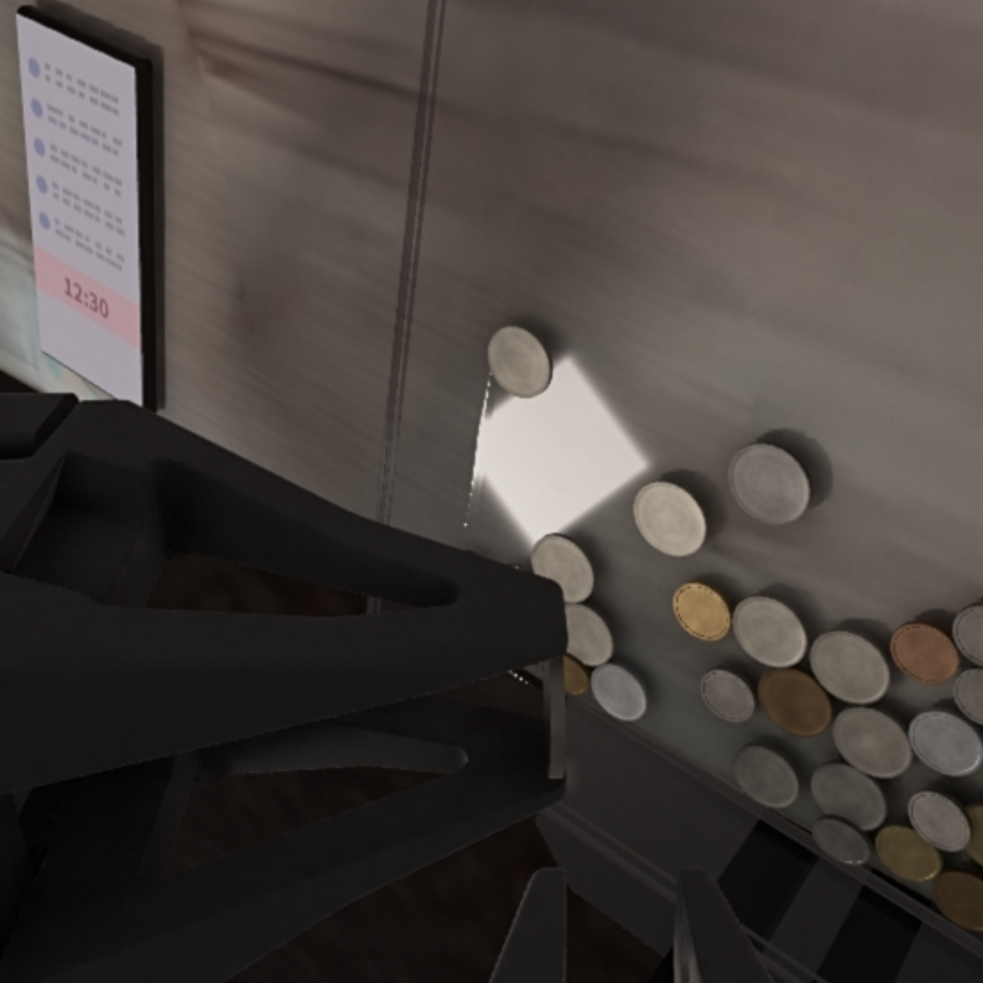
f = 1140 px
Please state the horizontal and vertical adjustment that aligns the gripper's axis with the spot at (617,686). 0.010 m to the right; 0.149 m down
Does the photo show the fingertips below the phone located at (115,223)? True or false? true
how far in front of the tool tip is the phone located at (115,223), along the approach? 0.341 m
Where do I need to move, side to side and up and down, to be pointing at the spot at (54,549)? 0.074 m to the left; 0.022 m up
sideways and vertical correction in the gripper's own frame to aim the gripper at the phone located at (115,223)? 0.183 m to the left; 0.026 m down
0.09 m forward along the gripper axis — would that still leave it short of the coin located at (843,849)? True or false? true
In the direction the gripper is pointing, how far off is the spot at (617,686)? 0.214 m
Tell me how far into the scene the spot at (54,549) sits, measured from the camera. 0.150 m
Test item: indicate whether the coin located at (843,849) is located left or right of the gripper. right
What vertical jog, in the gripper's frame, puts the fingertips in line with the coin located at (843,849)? 0.173 m down
